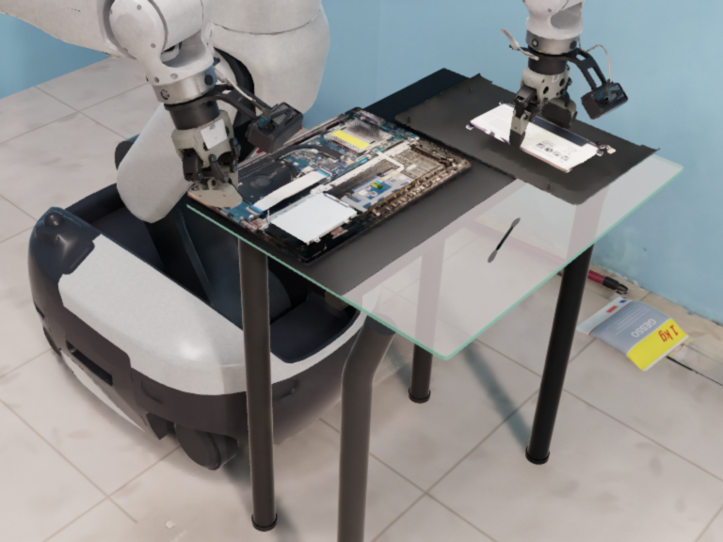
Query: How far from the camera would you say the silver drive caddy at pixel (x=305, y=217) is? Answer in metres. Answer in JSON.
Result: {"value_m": 1.40}
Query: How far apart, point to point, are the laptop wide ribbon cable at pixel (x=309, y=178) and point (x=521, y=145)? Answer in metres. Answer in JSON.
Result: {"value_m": 0.33}
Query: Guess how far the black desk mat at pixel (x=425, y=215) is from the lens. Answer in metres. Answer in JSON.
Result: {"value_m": 1.44}
